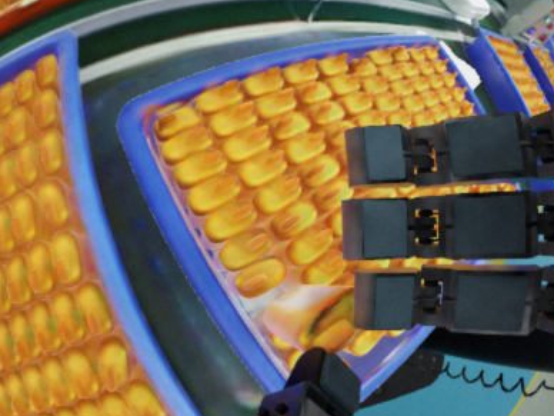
Question: Need depth of the spot at pixel [347, 50] from the camera. Tell me briefly.
Answer: It's roughly 27.6 cm from the lens.

Question: Distance from camera to the yellow-orange container at [226, 256]: does it exceed 40 cm? Reply YES or NO.
Answer: NO

Question: How far does the camera sit from the spot at pixel [249, 122]? Tell me briefly.
Answer: Around 22.2 cm.

Question: What's the range from the camera to the spot at pixel [276, 340]? Tell me briefly.
Answer: About 19.4 cm from the camera.

Question: Which lies at the greater depth: the spot at pixel [379, 155] or the spot at pixel [176, 92]? Tell me briefly.
Answer: Farther: the spot at pixel [176, 92]

